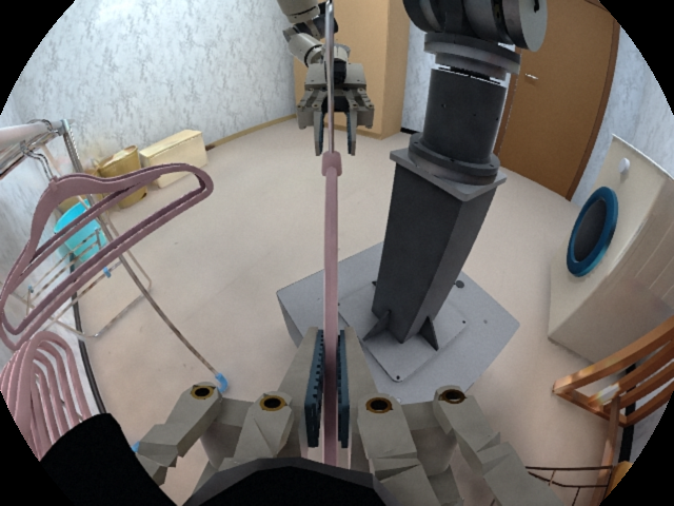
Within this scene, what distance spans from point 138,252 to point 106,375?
2.559ft

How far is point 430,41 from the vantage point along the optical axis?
20.0 cm

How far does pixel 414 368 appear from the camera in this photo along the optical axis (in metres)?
0.494

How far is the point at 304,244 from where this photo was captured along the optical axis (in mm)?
1229

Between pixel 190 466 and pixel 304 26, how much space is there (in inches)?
52.16

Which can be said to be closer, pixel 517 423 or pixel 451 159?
pixel 451 159

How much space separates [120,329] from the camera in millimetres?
818

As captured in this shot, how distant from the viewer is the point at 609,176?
592mm

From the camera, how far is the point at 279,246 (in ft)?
3.997

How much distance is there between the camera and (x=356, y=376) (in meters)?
0.070

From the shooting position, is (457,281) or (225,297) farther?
(225,297)

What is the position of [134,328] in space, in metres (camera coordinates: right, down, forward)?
(-0.912, 0.339, 0.833)

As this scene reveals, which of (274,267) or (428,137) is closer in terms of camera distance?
(428,137)

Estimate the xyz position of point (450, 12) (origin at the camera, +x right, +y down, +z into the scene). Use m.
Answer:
(0.122, -0.260, 0.161)

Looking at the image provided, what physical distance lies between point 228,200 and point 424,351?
1.489 metres

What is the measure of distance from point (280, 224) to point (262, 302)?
51.3 cm

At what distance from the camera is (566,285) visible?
0.811 metres
